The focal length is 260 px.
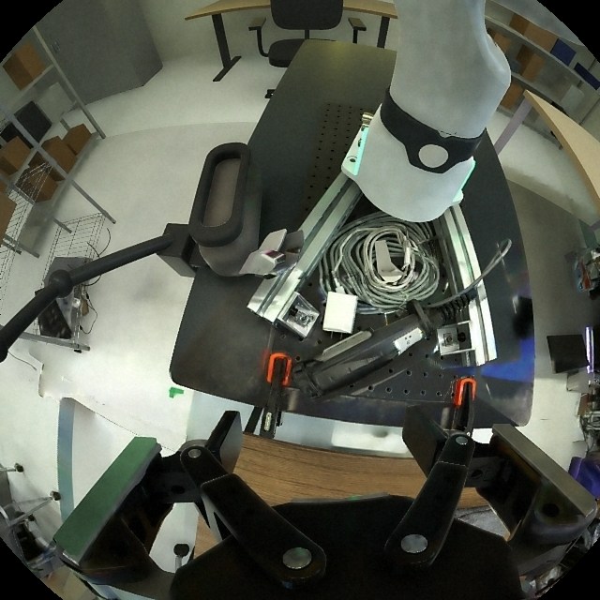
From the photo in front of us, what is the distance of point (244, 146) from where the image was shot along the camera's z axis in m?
0.318

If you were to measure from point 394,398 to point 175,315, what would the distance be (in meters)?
1.085

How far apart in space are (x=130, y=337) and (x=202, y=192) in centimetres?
113.1

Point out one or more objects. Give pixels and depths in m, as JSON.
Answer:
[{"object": "white charger", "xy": [339, 312], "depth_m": 0.320}]

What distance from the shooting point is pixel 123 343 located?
1102 millimetres

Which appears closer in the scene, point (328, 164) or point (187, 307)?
point (187, 307)

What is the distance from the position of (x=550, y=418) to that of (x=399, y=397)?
1.568 metres

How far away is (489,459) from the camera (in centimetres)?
6.8

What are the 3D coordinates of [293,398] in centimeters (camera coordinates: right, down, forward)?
(-0.8, 13.0, 33.0)

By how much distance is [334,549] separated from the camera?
0.138ft

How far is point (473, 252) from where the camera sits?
1.077 ft

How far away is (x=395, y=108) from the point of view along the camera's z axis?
0.648 feet

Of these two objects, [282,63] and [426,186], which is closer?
[426,186]

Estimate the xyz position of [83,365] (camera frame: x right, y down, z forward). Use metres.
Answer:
(-1.181, 0.356, 1.069)

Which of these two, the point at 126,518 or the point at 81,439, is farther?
the point at 81,439

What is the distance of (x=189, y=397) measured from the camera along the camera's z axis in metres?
1.035

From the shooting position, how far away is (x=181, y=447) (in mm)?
88

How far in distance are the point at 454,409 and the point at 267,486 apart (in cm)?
30.2
